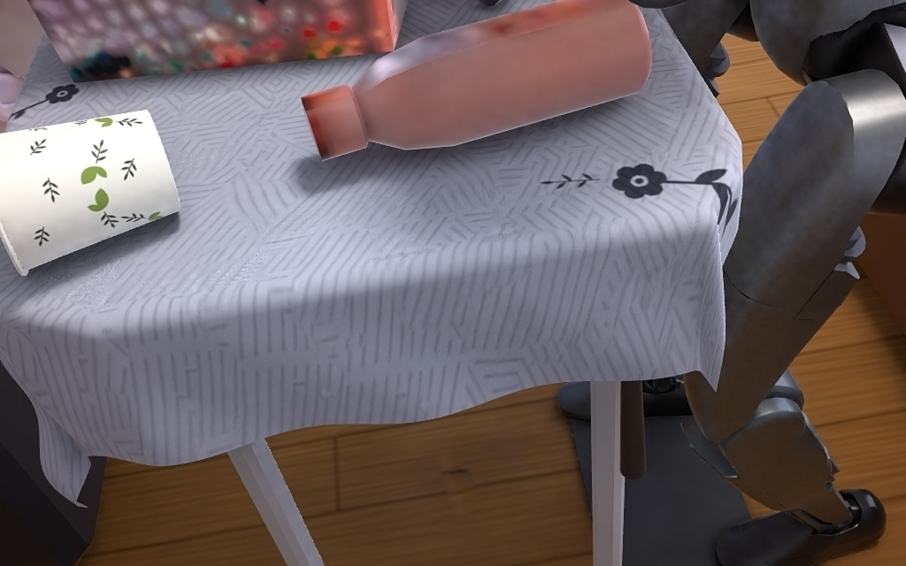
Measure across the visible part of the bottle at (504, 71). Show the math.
Actual size ~ 17.7 cm
Edge pixels: (308, 128), (648, 31)
Apparent size = sqrt((648 - 308)**2 + (128 - 31)**2) = 354 px
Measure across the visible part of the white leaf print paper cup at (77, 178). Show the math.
Actual size ~ 5.9 cm
Edge pixels: (59, 123), (98, 242)
Apparent size = sqrt((98 - 59)**2 + (242 - 123)**2) = 125 px
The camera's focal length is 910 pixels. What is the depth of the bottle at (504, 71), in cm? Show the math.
Distance = focal length * actual size / apparent size = 910 * 17.7 / 354 = 45.5 cm
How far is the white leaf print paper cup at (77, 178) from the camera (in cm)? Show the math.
Distance = focal length * actual size / apparent size = 910 * 5.9 / 125 = 43.0 cm
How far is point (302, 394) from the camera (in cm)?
47.2
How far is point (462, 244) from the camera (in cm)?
43.1
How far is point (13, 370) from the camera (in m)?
0.484
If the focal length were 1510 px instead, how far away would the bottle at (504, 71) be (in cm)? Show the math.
Distance = focal length * actual size / apparent size = 1510 * 17.7 / 354 = 75.5 cm
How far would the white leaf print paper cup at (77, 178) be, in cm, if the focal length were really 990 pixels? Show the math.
Distance = focal length * actual size / apparent size = 990 * 5.9 / 125 = 46.7 cm
